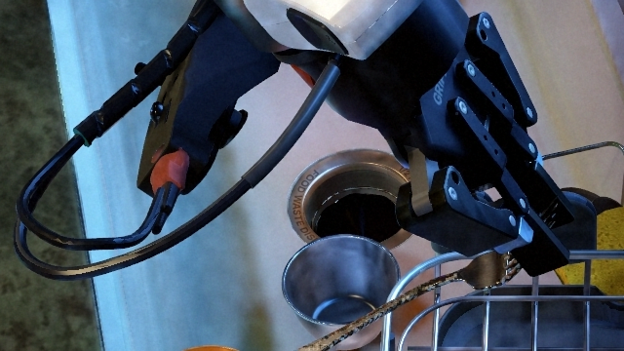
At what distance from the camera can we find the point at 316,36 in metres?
0.836

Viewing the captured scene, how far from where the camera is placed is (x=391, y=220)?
170.7cm

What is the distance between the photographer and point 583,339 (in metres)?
1.255

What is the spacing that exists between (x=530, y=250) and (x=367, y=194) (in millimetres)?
753

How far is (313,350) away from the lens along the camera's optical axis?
104.7cm

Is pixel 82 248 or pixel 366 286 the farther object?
pixel 366 286

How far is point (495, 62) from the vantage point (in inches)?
38.15

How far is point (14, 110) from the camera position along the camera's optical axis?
144.7cm

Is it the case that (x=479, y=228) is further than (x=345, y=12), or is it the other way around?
(x=479, y=228)

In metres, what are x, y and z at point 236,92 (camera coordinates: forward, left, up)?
(0.894, 0.033, 0.037)

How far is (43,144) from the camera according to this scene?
1.422 m

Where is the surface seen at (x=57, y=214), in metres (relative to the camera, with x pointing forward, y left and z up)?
(1.379, 0.172, -0.026)

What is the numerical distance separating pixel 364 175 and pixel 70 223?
388 millimetres

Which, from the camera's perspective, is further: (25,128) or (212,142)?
(25,128)

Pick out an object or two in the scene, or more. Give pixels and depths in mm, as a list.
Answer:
- metal fork [494, 268]: 993 mm
- wire sink caddy [565, 152]: 1464 mm

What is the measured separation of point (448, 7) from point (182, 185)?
0.140 m

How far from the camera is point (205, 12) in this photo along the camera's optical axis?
914mm

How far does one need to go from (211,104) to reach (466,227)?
12.5 cm
